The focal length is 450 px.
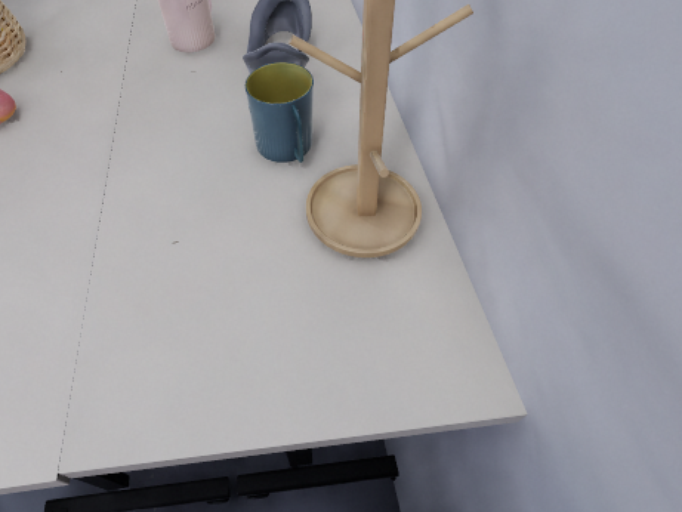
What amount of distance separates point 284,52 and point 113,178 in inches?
10.95

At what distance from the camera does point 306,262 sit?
48.7cm

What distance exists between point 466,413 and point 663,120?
27.2 cm

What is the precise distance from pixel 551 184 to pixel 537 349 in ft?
0.437

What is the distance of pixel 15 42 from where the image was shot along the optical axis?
0.644 metres

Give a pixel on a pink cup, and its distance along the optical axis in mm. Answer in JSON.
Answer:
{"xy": [178, 6], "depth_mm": 616}

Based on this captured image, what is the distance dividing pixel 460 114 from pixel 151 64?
0.511m

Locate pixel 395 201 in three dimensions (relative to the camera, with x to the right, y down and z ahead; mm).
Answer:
(51, -68, 525)

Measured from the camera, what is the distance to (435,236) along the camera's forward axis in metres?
0.515

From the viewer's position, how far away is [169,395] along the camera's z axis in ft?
1.327

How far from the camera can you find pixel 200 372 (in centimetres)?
41.8

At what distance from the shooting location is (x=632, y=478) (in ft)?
1.023

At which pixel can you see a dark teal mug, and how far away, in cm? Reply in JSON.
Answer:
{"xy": [284, 129], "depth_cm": 51.3}

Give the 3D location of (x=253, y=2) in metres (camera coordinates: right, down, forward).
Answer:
(-0.173, -0.476, 0.773)

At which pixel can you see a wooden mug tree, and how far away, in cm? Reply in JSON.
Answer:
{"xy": [372, 218], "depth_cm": 51.1}

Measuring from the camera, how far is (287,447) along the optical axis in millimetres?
402

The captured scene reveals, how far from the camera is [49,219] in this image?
49.6cm
